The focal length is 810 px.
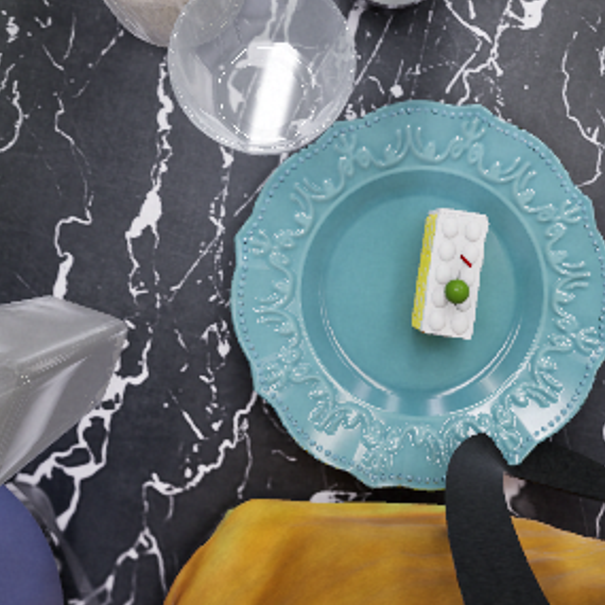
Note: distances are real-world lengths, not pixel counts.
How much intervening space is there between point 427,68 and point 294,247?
0.128 metres

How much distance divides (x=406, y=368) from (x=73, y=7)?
10.66 inches

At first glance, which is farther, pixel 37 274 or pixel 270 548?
pixel 37 274

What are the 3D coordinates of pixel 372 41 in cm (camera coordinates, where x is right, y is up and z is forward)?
(4.0, 14.8, 44.5)

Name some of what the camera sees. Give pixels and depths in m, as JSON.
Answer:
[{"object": "teal plate", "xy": [550, 308], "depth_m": 0.442}, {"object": "clear glass bottle", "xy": [9, 374], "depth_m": 0.277}]

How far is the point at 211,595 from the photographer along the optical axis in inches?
15.92

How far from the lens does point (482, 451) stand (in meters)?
0.424

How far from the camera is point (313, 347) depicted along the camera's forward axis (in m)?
0.443

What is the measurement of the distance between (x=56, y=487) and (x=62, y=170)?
17.0 cm

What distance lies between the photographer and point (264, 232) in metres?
0.430

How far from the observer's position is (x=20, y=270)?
17.75 inches

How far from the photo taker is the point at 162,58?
17.48 inches

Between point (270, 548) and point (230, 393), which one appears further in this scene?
point (230, 393)

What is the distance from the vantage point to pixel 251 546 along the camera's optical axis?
1.356 ft

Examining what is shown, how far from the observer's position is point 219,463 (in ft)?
1.507

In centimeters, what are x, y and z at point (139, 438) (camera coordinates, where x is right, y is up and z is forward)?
(-8.8, -7.2, 45.8)

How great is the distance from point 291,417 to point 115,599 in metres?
0.139
